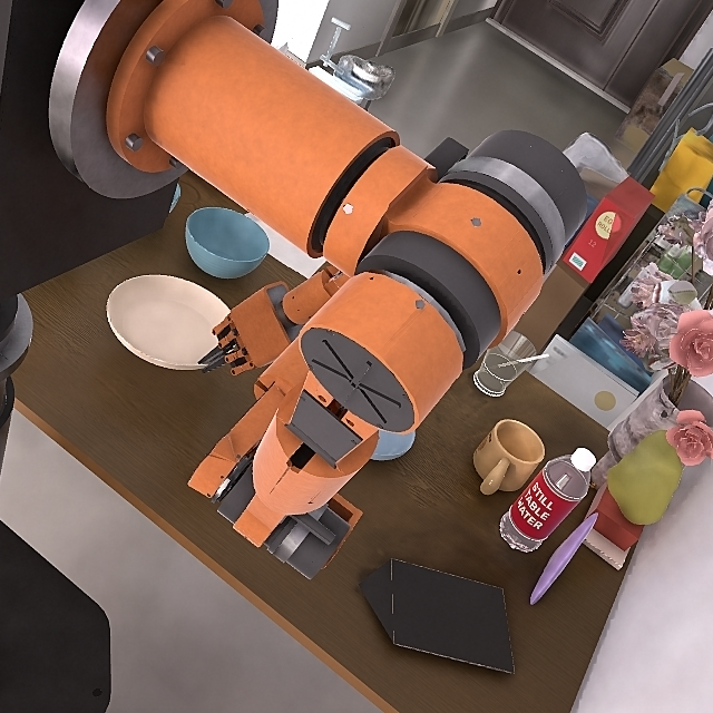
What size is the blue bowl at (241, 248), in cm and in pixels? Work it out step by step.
Actual span: about 14.2 cm
Edges: (186, 242), (269, 242)
Apparent span = 269 - 186 = 83 px
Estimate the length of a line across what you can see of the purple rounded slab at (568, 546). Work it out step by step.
Actual span: about 15.0 cm
Edges: (530, 601), (590, 515)
Apparent span = sqrt((590 - 530)^2 + (601 - 515)^2) = 105 px
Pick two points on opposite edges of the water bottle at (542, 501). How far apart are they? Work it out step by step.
Actual span: about 6.8 cm
Edges: (526, 488), (563, 519)
Apparent span = sqrt((563 - 526)^2 + (519 - 488)^2) = 48 px
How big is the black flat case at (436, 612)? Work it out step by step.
Actual span: about 20.5 cm
Edges: (364, 594), (508, 630)
Apparent span = sqrt((508 - 364)^2 + (630 - 594)^2) = 148 px
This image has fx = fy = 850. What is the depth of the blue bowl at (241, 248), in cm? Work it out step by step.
Depth = focal length * actual span / apparent span = 850 * 14.2 / 83 = 145.4 cm
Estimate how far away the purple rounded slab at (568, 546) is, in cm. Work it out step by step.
Depth = focal length * actual span / apparent span = 850 * 15.0 / 105 = 121.4 cm
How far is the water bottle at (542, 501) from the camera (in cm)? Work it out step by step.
Depth = focal length * actual span / apparent span = 850 * 6.8 / 48 = 120.4 cm
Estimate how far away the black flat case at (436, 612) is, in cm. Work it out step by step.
Depth = focal length * actual span / apparent span = 850 * 20.5 / 148 = 117.7 cm
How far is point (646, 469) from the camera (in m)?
1.277
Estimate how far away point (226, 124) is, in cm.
43.6
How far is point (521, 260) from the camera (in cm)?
42.2
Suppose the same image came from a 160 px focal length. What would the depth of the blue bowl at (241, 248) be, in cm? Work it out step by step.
Depth = focal length * actual span / apparent span = 160 * 14.2 / 83 = 27.4 cm
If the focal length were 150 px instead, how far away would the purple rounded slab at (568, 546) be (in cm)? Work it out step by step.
Depth = focal length * actual span / apparent span = 150 * 15.0 / 105 = 21.4 cm
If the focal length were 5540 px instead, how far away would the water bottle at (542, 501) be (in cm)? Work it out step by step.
Depth = focal length * actual span / apparent span = 5540 * 6.8 / 48 = 784.8 cm
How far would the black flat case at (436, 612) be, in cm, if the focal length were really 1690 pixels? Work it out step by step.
Depth = focal length * actual span / apparent span = 1690 * 20.5 / 148 = 234.1 cm
